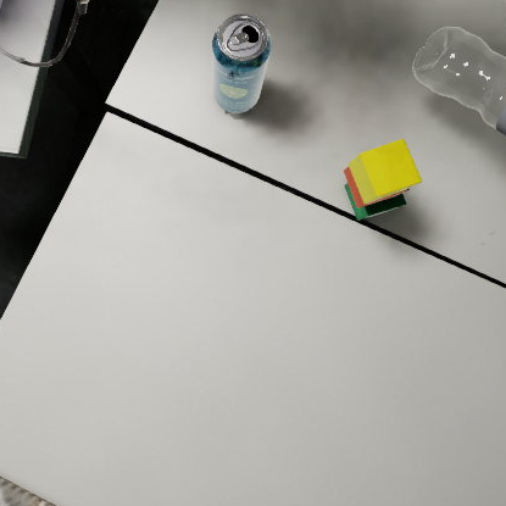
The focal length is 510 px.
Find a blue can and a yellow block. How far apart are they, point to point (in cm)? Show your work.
Blue can: pixel (232, 51), depth ~ 54.4 cm
Yellow block: pixel (395, 168), depth ~ 52.5 cm
Offset in the image plane ~ 21.0 cm
Depth offset = 54.4 - 52.5 = 1.9 cm
Distance = sqrt(offset in the image plane**2 + depth offset**2) = sqrt(21.0**2 + 1.9**2) = 21.1 cm
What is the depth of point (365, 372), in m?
0.629
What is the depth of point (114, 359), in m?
0.646
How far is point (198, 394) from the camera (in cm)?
63.3
